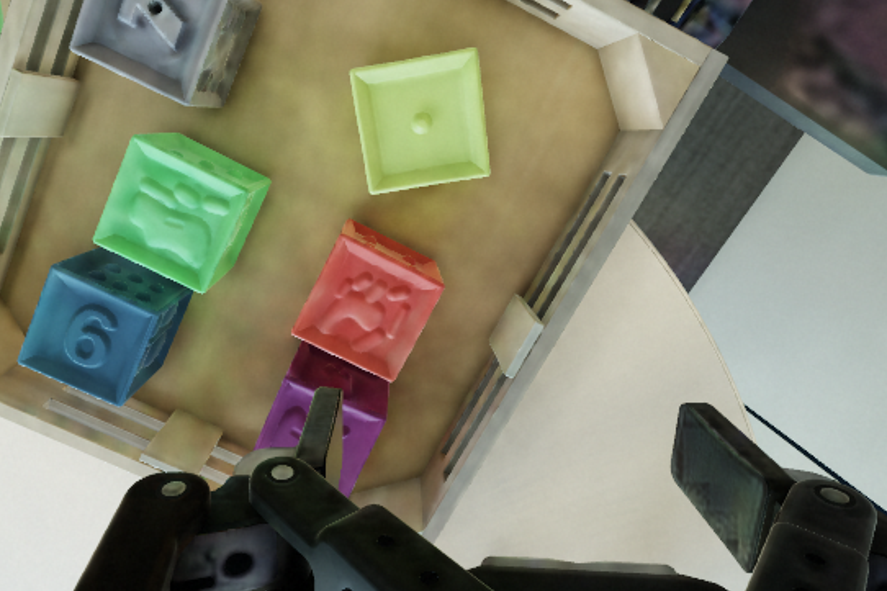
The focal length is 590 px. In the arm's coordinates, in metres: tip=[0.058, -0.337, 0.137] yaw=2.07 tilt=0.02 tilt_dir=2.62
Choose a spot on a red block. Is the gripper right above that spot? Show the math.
Red block: at (367, 300)
Spot straight below the gripper: (448, 275)
Error right in the picture ~ -0.042 m
Error up in the picture ~ 0.000 m
Picture right, in the arm's axes = (cos(yaw), sin(yaw)) = (cos(2.07), sin(2.07)) = (-0.479, 0.878)
Picture up, in the arm's axes = (-sin(yaw), cos(yaw)) = (-0.878, -0.479)
Move = error right * picture right + error up * picture up = -0.042 * (-0.479, 0.878) + 0.000 * (-0.878, -0.479) = (0.020, -0.037) m
Target = tip + move = (0.058, -0.337) + (0.020, -0.037) = (0.078, -0.374) m
Distance to move = sqrt(0.020**2 + (-0.037)**2) = 0.042 m
Lined up (within 0.02 m)? 0.042 >= 0.02, so no
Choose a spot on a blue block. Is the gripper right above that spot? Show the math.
Blue block: at (84, 329)
Spot straight below the gripper: (448, 275)
Error right in the picture ~ -0.177 m
Error up in the picture ~ -0.019 m
Picture right, in the arm's axes = (cos(yaw), sin(yaw)) = (cos(2.07), sin(2.07)) = (-0.479, 0.878)
Picture up, in the arm's axes = (-sin(yaw), cos(yaw)) = (-0.878, -0.479)
Move = error right * picture right + error up * picture up = -0.177 * (-0.479, 0.878) + (-0.019) * (-0.878, -0.479) = (0.101, -0.146) m
Target = tip + move = (0.058, -0.337) + (0.101, -0.146) = (0.159, -0.483) m
Distance to move = sqrt(0.101**2 + (-0.146)**2) = 0.178 m
Lined up (within 0.02 m)? 0.178 >= 0.02, so no
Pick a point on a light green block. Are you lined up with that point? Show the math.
Light green block: at (416, 144)
Spot straight below the gripper: (448, 275)
Error right in the picture ~ -0.021 m
Error up in the picture ~ 0.070 m
Picture right, in the arm's axes = (cos(yaw), sin(yaw)) = (cos(2.07), sin(2.07)) = (-0.479, 0.878)
Picture up, in the arm's axes = (-sin(yaw), cos(yaw)) = (-0.878, -0.479)
Move = error right * picture right + error up * picture up = -0.021 * (-0.479, 0.878) + 0.070 * (-0.878, -0.479) = (-0.051, -0.052) m
Target = tip + move = (0.058, -0.337) + (-0.051, -0.052) = (0.007, -0.389) m
Distance to move = sqrt((-0.051)**2 + (-0.052)**2) = 0.073 m
Lined up (within 0.02 m)? 0.073 >= 0.02, so no
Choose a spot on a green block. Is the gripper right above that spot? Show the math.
Green block: at (198, 216)
Spot straight below the gripper: (448, 275)
Error right in the picture ~ -0.118 m
Error up in the picture ~ 0.037 m
Picture right, in the arm's axes = (cos(yaw), sin(yaw)) = (cos(2.07), sin(2.07)) = (-0.479, 0.878)
Picture up, in the arm's axes = (-sin(yaw), cos(yaw)) = (-0.878, -0.479)
Move = error right * picture right + error up * picture up = -0.118 * (-0.479, 0.878) + 0.037 * (-0.878, -0.479) = (0.024, -0.121) m
Target = tip + move = (0.058, -0.337) + (0.024, -0.121) = (0.082, -0.458) m
Distance to move = sqrt(0.024**2 + (-0.121)**2) = 0.123 m
Lined up (within 0.02 m)? 0.123 >= 0.02, so no
